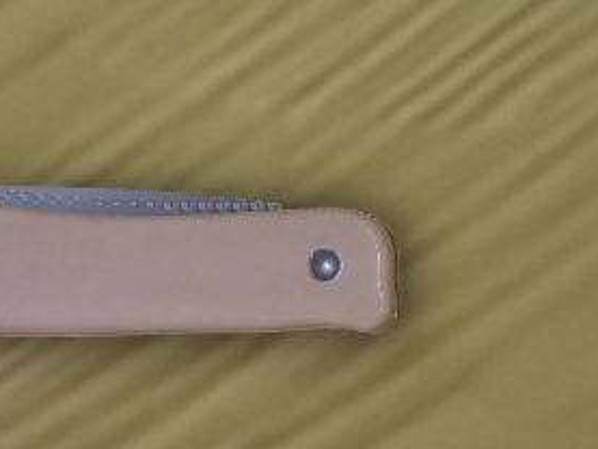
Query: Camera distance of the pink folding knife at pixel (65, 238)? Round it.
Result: Approximately 0.92 metres.
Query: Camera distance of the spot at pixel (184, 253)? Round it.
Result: Approximately 0.92 metres.
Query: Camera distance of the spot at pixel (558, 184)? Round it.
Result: Approximately 0.91 metres.
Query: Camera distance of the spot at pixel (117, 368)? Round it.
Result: Approximately 0.93 metres.
